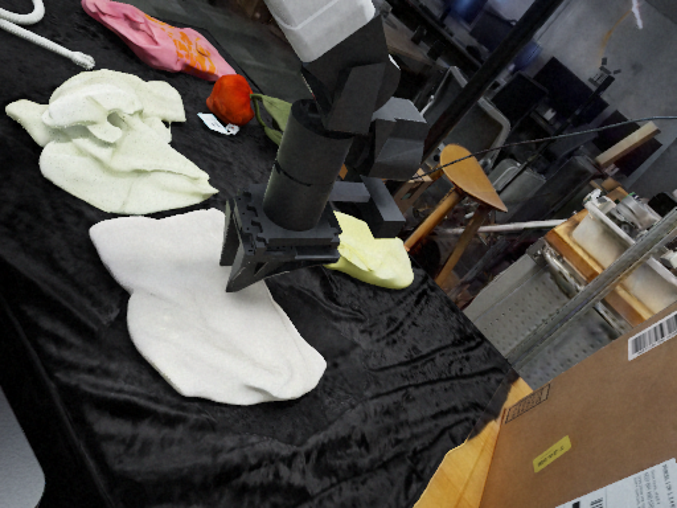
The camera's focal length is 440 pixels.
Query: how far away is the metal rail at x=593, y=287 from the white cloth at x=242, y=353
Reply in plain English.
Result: Roughly 94.8 centimeters in a straight line.
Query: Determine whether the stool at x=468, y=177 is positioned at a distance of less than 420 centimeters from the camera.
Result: Yes
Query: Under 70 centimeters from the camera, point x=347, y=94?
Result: Yes
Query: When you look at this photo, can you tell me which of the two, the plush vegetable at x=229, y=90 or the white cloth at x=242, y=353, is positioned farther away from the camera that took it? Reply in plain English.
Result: The plush vegetable is further away.
